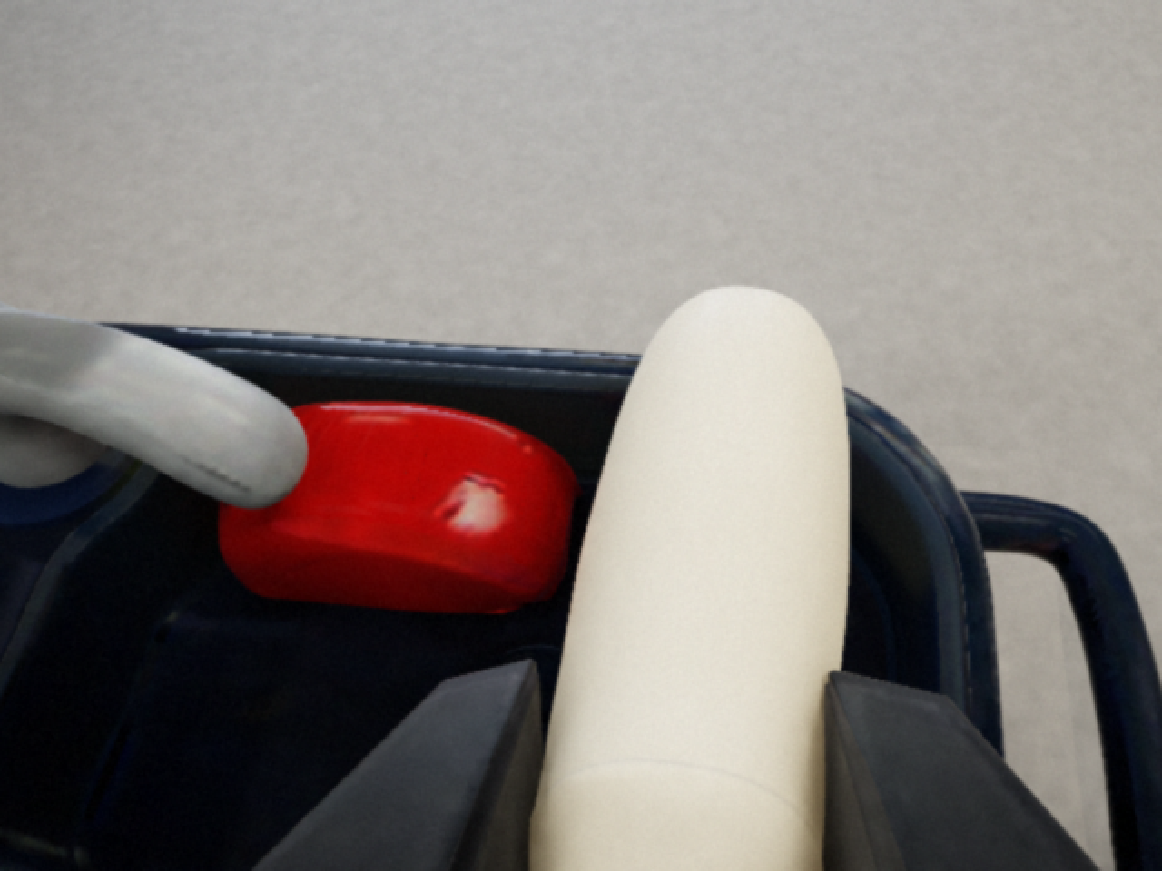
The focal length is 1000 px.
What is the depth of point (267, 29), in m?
1.107
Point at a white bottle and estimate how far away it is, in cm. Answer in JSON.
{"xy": [721, 467], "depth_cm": 10.2}
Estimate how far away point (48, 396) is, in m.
0.129
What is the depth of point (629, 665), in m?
0.090
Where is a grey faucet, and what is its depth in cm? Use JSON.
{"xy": [98, 374], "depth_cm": 13.0}
